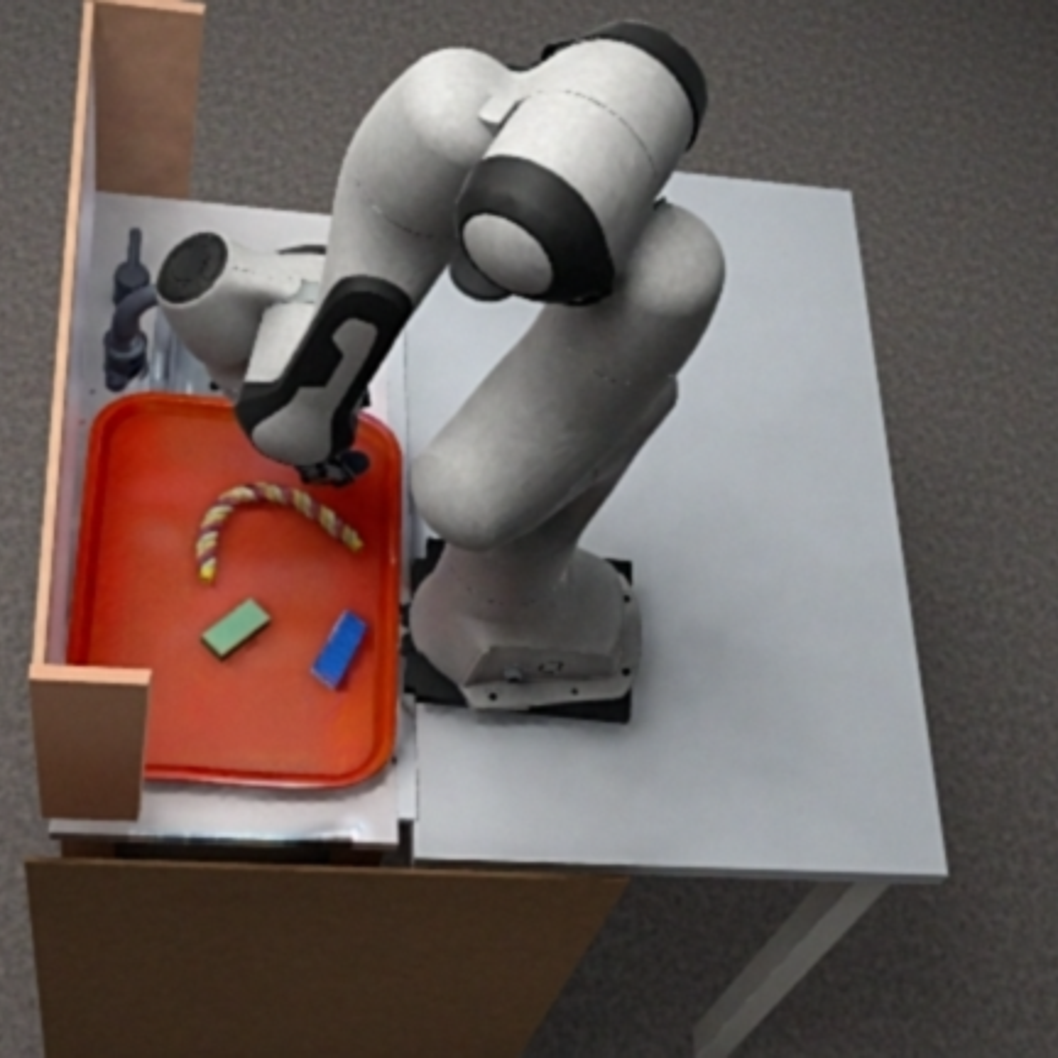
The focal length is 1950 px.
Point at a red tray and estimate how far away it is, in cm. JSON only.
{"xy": [153, 618], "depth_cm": 180.9}
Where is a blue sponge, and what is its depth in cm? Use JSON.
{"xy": [331, 672], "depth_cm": 180.5}
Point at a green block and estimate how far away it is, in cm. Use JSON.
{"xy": [248, 615], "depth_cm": 181.5}
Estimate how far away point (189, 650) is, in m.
1.801
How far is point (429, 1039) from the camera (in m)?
2.222
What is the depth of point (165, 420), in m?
1.920
